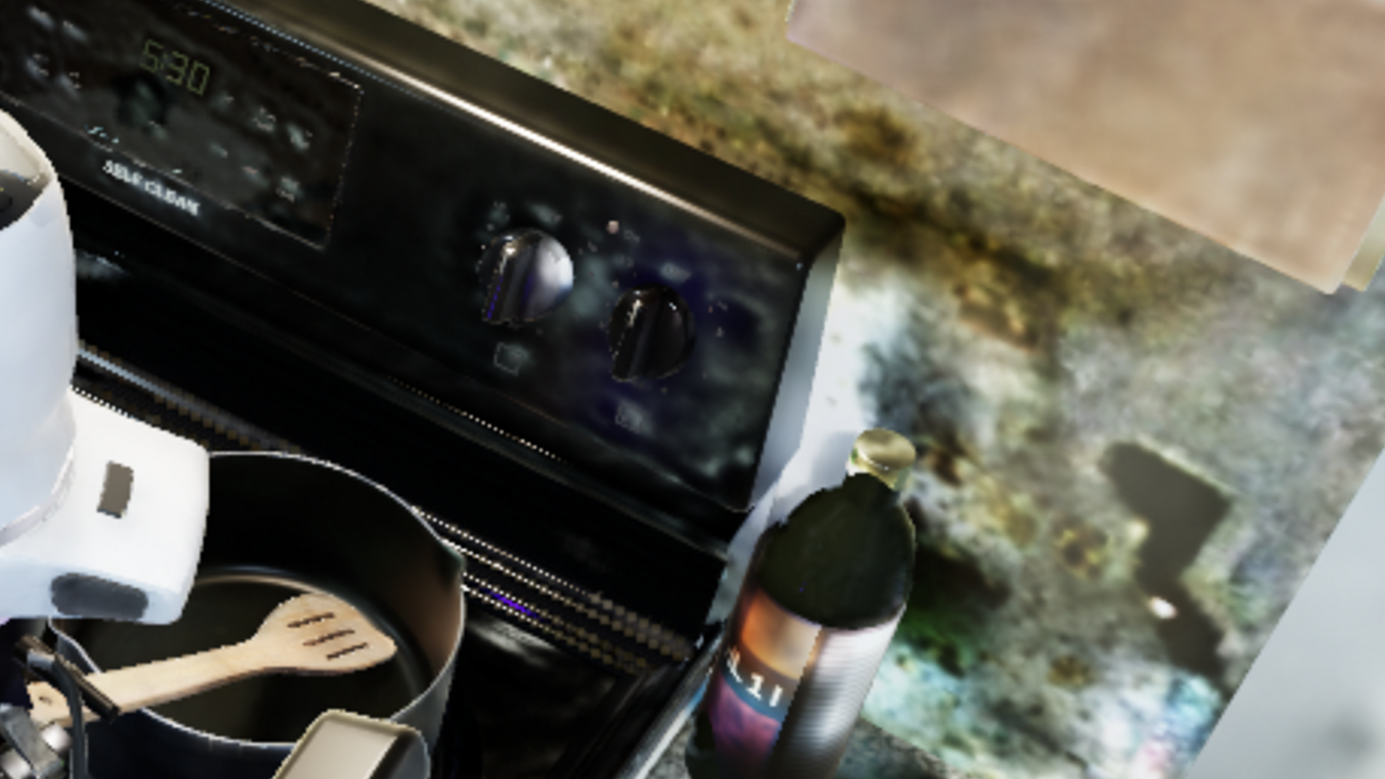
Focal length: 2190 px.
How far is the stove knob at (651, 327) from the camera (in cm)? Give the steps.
Actual span ≈ 5.0 cm
Edge pixels: (648, 282), (656, 378)
Span in the image = √((656 - 648)² + (378 - 282)²) = 96 px
Distance = focal length · actual span / span in the image = 2190 · 5.0 / 96 = 114.1 cm
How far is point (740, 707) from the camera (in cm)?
119.9
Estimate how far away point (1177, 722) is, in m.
1.197
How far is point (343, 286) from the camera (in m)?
1.200
